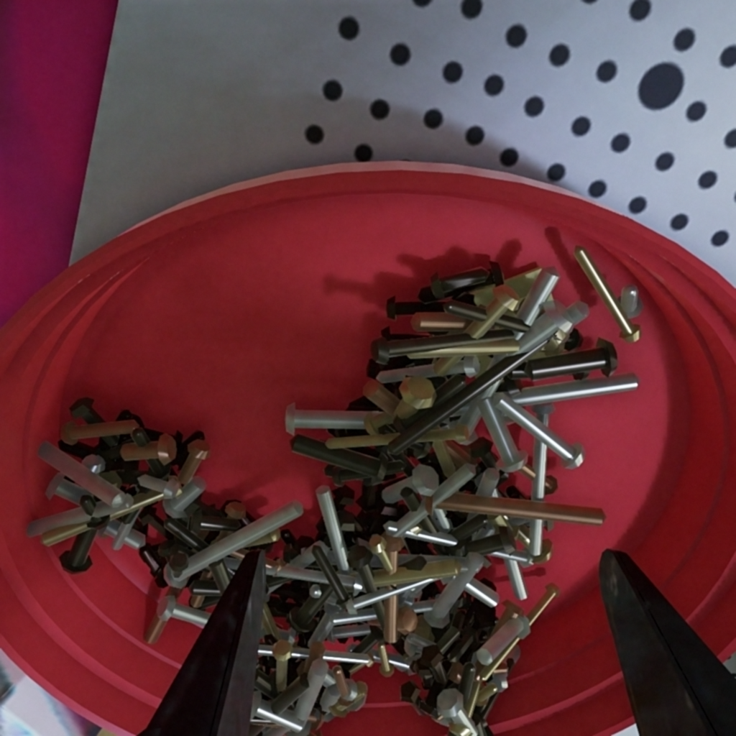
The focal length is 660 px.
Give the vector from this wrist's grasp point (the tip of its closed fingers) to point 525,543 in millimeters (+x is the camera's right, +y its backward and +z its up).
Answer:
(21, -32, -7)

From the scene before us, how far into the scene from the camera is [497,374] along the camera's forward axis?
0.098 metres

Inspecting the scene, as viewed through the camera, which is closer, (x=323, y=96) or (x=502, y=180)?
(x=502, y=180)

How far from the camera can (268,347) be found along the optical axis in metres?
0.111

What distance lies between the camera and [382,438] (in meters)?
0.107

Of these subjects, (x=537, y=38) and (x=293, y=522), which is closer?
(x=537, y=38)

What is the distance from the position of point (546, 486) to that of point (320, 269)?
0.184 ft

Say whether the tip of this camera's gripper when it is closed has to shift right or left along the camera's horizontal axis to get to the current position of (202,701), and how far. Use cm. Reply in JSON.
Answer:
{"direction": "left", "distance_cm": 2.6}

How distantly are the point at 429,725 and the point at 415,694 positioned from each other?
2.8cm

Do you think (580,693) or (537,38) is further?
(580,693)

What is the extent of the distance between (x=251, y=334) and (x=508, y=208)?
0.150ft

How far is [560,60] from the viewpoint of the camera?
0.089 meters

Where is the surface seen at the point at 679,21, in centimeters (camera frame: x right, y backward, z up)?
(4.1, -8.6, 4.5)

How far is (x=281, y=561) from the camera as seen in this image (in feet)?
0.415

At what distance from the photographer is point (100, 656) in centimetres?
13.1

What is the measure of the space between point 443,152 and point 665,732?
0.256 feet

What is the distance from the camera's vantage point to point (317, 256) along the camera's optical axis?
0.335 ft

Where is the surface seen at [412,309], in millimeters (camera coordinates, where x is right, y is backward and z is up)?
(7, -102, 9)

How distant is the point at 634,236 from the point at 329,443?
6.0 centimetres

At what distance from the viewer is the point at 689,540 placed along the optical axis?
12.2cm

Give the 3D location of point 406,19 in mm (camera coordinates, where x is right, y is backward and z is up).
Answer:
(5, -86, 45)

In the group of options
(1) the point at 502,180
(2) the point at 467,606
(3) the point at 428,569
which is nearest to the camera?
(1) the point at 502,180

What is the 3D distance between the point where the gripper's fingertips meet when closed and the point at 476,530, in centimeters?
3.0

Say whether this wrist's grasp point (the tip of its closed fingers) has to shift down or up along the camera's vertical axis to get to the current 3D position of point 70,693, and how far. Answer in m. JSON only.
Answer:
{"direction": "down", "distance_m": 0.035}

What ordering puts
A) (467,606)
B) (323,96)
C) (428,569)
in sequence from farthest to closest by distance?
(467,606) > (428,569) > (323,96)

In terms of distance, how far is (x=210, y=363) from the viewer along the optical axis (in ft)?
0.371

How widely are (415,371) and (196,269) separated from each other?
38mm
